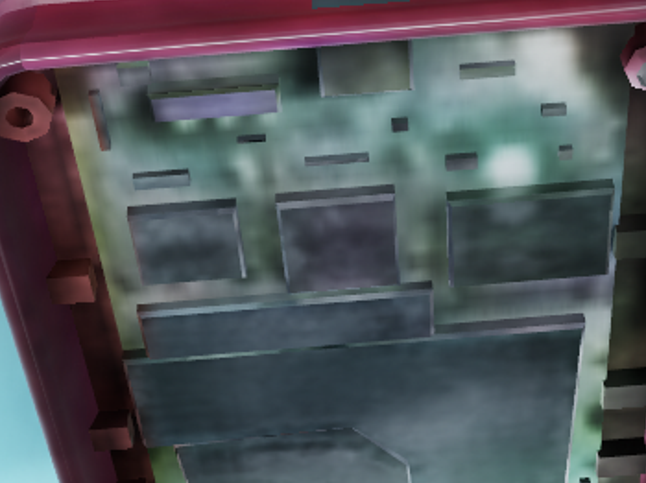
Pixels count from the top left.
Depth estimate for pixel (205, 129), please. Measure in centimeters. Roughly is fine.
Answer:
11cm
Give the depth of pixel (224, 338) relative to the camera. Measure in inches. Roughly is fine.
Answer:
5in
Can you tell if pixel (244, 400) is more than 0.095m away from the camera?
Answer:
yes
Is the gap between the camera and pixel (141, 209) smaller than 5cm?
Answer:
no
